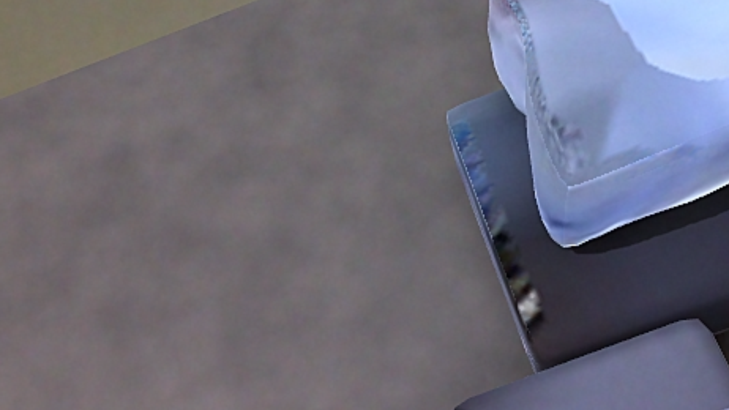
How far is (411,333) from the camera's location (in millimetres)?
615

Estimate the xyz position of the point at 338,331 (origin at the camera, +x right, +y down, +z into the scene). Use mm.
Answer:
(-12, 61, 622)

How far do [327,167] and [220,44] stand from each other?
0.108m

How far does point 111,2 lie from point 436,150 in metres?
0.520

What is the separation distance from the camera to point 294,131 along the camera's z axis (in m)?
0.685

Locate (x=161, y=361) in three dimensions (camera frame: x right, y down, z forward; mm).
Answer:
(-98, 76, 630)

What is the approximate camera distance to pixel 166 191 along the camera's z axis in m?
0.679

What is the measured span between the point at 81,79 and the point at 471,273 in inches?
10.11

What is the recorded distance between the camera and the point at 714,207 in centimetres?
56.7

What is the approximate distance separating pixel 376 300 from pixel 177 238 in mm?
112

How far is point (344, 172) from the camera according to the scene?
667mm

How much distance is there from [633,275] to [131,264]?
0.258 meters

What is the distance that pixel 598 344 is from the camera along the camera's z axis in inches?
21.64

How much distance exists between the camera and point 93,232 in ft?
2.212

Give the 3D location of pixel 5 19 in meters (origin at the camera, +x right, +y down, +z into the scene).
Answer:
(-0.308, -0.159, 1.107)

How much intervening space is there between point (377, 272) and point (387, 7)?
0.546 feet

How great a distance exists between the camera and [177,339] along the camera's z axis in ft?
2.083

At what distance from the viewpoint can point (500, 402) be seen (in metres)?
0.539
